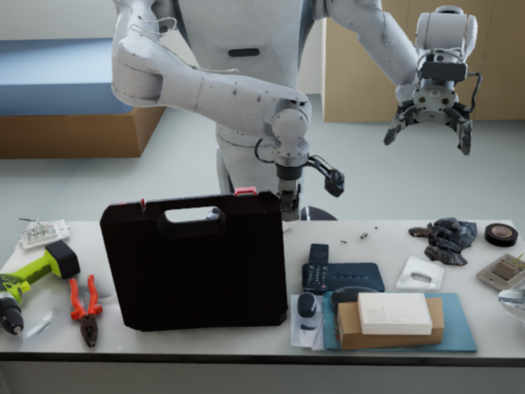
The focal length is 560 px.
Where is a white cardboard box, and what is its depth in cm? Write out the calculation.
Location: (391, 311)
Opposite edges: (359, 313), (429, 313)
Apparent span = 429 - 359 = 70 px
True span ≈ 12.5 cm
Distance = focal length · true span / apparent span = 560 · 12.5 / 70 = 100.0 cm
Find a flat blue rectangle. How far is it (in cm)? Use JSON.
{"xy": [459, 336], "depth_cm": 103.7}
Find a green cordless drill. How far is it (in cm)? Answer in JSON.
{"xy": [13, 322], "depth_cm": 105.9}
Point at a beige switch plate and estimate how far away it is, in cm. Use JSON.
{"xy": [510, 271], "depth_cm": 116.7}
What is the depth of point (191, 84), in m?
1.058
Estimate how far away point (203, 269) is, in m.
0.973
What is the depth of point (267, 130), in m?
1.147
